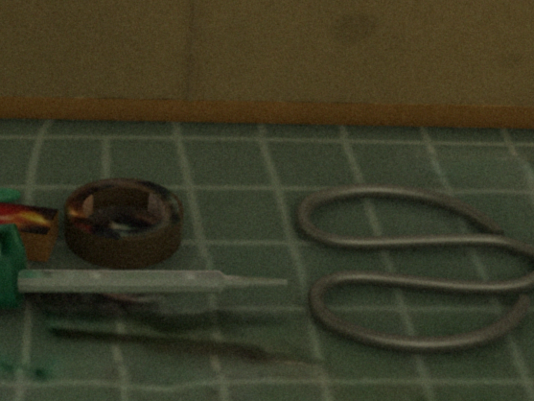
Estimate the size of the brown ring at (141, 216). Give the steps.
Actual size ~ 5.7 cm
Opposite edges: (64, 223), (182, 223)
Size in the image = 182 - 64 = 118 px
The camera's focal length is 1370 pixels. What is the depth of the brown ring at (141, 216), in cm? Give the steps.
Distance from the camera = focal length * actual size / size in the image = 1370 * 5.7 / 118 = 66.2 cm
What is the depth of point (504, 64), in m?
0.75
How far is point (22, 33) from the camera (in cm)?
74.3
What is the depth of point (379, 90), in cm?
76.3
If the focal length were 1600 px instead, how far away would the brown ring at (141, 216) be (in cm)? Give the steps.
Distance from the camera = focal length * actual size / size in the image = 1600 * 5.7 / 118 = 77.3 cm
